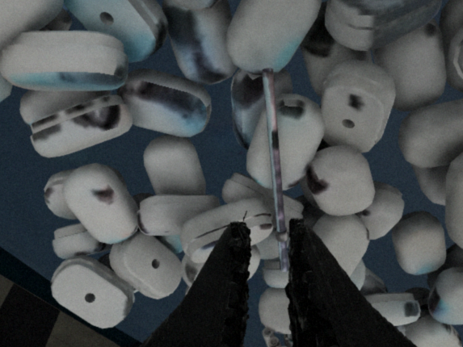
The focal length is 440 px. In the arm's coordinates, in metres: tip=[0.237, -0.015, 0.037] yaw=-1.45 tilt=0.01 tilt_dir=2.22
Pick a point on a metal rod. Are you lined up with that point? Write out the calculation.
Metal rod: pixel (268, 89)
Spot straight below the gripper: (266, 146)
Gap right in the image: about -0.001 m
Gap up in the image: about 0.020 m
Image right, in the arm's axes = (cos(yaw), sin(yaw)) = (cos(-1.45), sin(-1.45)) = (0.121, -0.993)
Image up, in the arm's axes = (-sin(yaw), cos(yaw)) = (0.993, 0.121)
Move = gap right * image right + gap up * image up = -0.001 * (0.121, -0.993) + 0.020 * (0.993, 0.121) = (0.020, 0.003) m
Goal = tip + move = (0.237, -0.015) + (0.020, 0.003) = (0.257, -0.012) m
Distance to move = sqrt(0.020^2 + 0.003^2) = 0.02022 m
Lined up (within 0.02 m)? 0.02022 >= 0.02, so no
